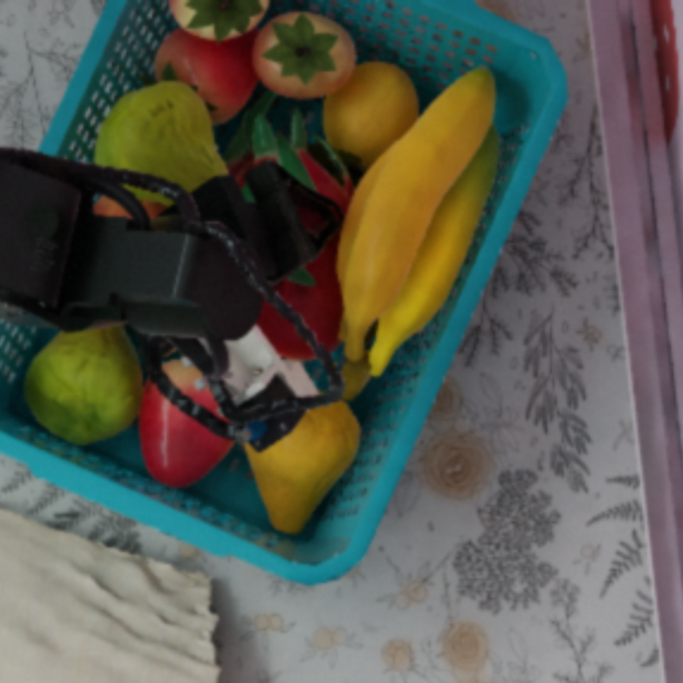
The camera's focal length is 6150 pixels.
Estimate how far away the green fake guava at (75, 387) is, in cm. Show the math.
Real size ≈ 6.9 cm
Opposite edges: (24, 392), (142, 381)
Size in the image = sqrt((142 - 24)^2 + (392 - 381)^2) = 119 px
Distance = focal length * real size / size in the image = 6150 * 6.9 / 119 = 356.6 cm
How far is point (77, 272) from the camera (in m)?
3.36
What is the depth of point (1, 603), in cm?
353.5
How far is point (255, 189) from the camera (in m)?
3.47
